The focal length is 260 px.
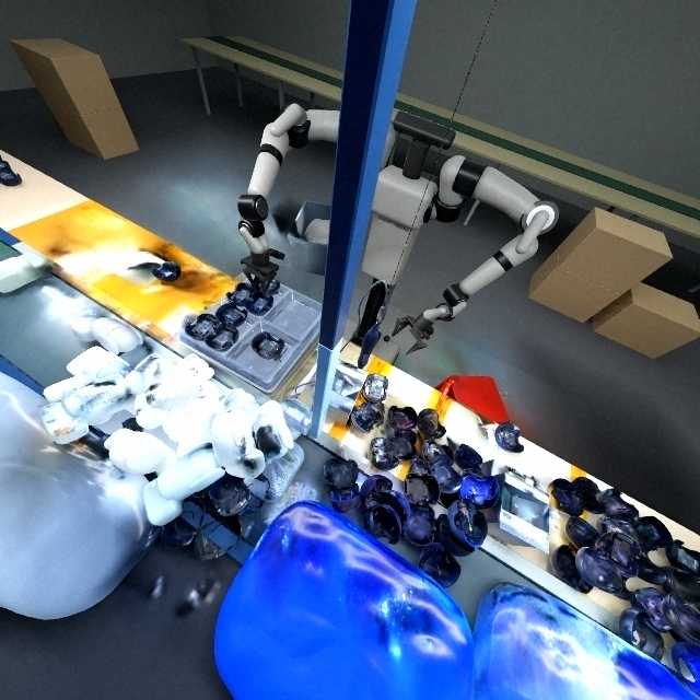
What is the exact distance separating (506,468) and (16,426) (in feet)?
4.283

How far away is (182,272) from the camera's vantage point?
3.739 feet

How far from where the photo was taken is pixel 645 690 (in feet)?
1.790

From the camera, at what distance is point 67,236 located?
115.5cm

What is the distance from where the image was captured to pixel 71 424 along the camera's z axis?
2.061 feet

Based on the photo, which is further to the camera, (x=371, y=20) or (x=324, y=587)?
(x=324, y=587)

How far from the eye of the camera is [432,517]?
2.394 ft

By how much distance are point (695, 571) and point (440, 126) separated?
1.466m

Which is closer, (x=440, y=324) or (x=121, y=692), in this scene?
(x=121, y=692)

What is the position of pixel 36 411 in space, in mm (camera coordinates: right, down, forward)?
(-802, 158, 672)

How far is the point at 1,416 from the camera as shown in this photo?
2.113 feet

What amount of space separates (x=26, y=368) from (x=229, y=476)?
2.494ft

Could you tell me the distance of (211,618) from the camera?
1.925 ft

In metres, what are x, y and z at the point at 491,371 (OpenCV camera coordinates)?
(1.112, 0.167, 2.059)

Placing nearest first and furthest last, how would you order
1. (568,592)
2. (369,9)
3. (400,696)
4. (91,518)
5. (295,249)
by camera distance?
(369,9) → (400,696) → (91,518) → (568,592) → (295,249)

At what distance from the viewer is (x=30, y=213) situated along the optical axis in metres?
1.199

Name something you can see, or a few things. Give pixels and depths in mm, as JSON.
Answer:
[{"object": "open rectangular box", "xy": [523, 501], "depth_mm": 733}, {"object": "dark housing", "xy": [385, 458], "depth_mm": 817}]

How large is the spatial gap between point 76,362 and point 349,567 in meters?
0.972
